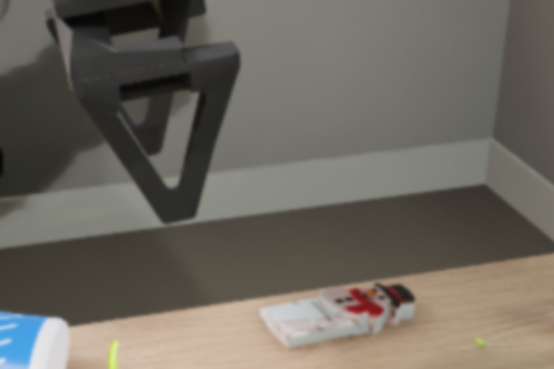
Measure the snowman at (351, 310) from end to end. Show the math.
Physical span ≈ 8.1 cm
Edges: (263, 325), (413, 301)
Span in pixels = √((413 − 263)² + (325 − 301)²) = 152 px
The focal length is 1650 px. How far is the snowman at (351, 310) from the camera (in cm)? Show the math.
Depth = focal length × physical span ÷ span in pixels = 1650 × 8.1 ÷ 152 = 87.9 cm
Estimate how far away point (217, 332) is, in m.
0.858
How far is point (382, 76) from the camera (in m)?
2.664
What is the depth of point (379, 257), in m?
2.557
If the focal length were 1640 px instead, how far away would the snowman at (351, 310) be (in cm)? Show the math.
Depth = focal length × physical span ÷ span in pixels = 1640 × 8.1 ÷ 152 = 87.4 cm
